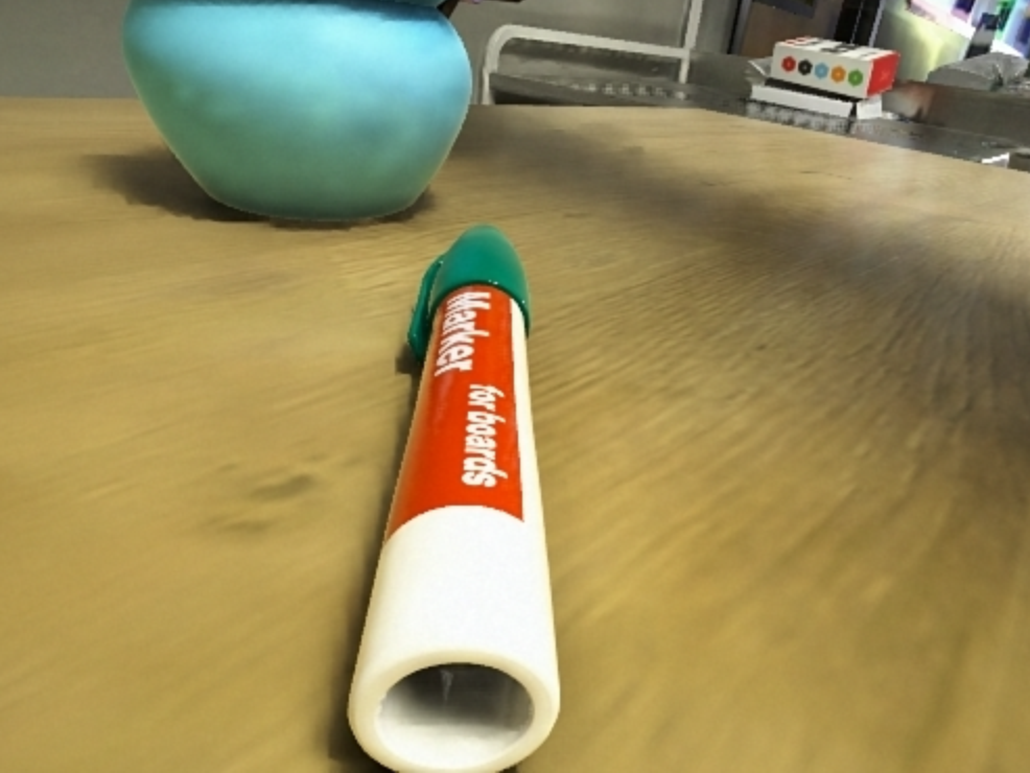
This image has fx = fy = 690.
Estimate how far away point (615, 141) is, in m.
0.460
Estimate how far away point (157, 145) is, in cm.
27.8
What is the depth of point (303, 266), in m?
0.176
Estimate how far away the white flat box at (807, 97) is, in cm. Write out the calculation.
Physical size: about 20.9 cm
Edge pixels: (752, 88), (881, 109)
Apparent size = sqrt((881 - 752)^2 + (109 - 88)^2) = 131 px
Distance from the camera = focal length * physical size / apparent size = 690 * 20.9 / 131 = 110.1 cm
